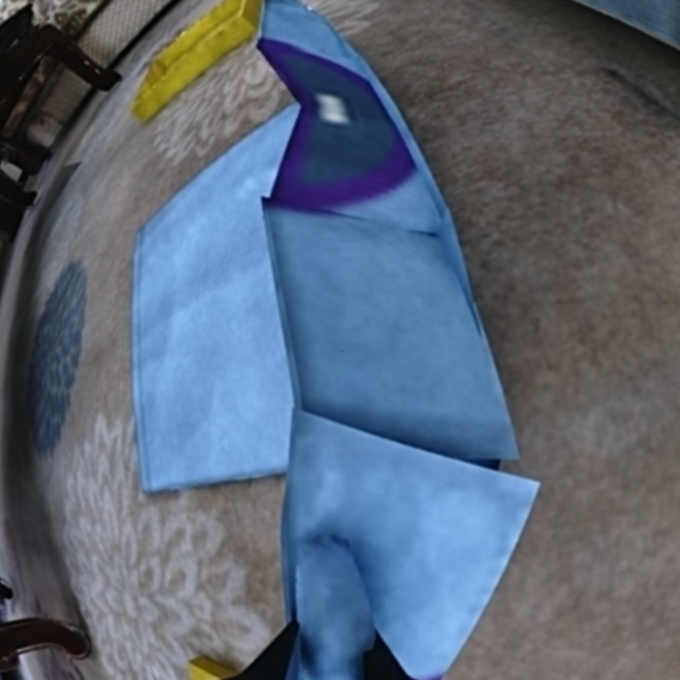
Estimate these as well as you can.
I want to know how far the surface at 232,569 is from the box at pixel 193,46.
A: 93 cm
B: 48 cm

A

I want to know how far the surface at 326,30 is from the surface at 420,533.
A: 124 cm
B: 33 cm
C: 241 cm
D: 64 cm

B

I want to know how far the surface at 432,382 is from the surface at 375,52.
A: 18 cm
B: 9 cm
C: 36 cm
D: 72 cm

C

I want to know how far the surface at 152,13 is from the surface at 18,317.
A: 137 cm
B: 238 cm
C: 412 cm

A

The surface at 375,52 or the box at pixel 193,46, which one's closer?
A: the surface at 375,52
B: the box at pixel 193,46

A

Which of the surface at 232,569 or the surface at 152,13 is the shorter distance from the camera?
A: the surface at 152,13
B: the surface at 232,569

B

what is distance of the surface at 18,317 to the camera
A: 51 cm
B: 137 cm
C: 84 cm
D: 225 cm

C

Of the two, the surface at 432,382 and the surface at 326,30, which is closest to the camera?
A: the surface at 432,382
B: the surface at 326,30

A

